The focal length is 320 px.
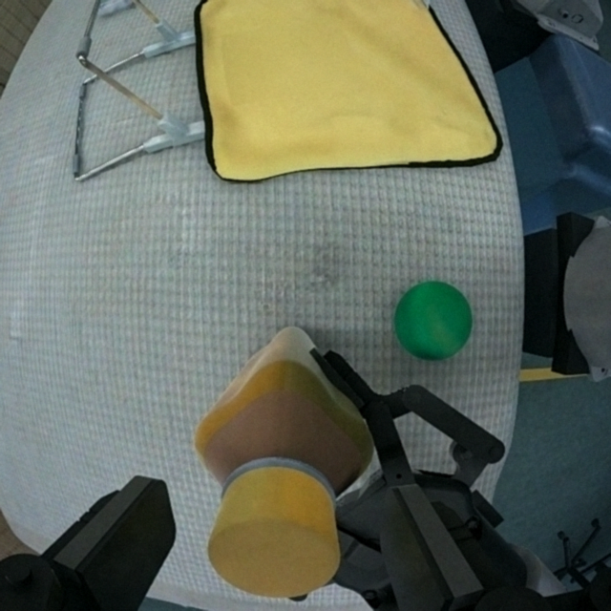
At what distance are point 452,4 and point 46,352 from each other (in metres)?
0.661

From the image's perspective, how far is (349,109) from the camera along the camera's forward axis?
253 millimetres

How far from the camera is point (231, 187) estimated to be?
0.257m

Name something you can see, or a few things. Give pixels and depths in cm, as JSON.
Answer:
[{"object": "green ball", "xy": [431, 325], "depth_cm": 20.2}, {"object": "wire stand", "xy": [182, 131], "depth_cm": 23.5}]

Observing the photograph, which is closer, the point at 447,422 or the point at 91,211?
the point at 447,422

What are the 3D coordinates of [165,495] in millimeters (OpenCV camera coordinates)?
(-35, 47, 63)

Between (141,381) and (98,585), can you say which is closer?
(98,585)

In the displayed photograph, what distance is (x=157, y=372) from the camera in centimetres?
25.9

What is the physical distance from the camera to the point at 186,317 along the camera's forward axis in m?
0.259

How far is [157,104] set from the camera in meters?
0.255

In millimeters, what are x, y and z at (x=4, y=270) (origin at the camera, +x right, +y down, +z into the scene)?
(-360, -42, 254)

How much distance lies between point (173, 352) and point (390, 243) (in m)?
0.211

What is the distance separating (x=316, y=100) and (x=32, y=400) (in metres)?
0.442

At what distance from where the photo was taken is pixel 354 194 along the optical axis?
0.258m

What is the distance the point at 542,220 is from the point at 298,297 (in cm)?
59.9

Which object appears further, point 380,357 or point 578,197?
point 578,197

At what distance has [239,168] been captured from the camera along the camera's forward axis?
247 millimetres

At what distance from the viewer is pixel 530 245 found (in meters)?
0.302
